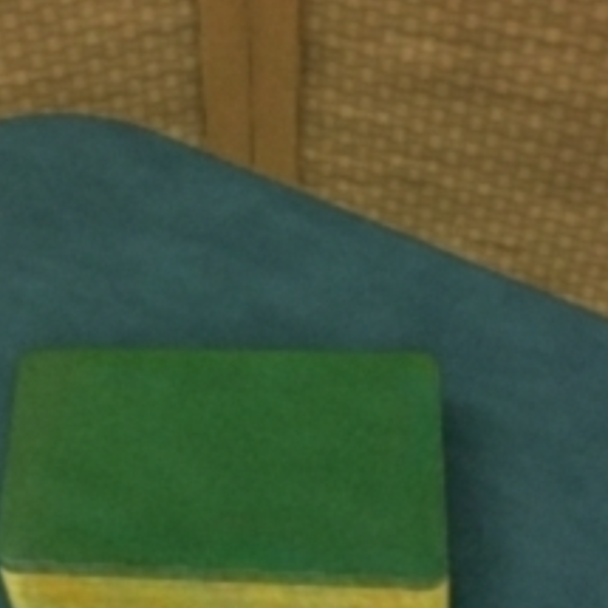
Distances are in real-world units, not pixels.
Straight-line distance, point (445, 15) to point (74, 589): 54.7 centimeters.
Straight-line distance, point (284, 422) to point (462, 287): 8.8 centimeters.
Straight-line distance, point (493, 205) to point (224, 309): 53.2 centimeters.
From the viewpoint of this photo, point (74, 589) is 34.2 centimeters away.
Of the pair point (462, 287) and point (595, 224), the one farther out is point (595, 224).
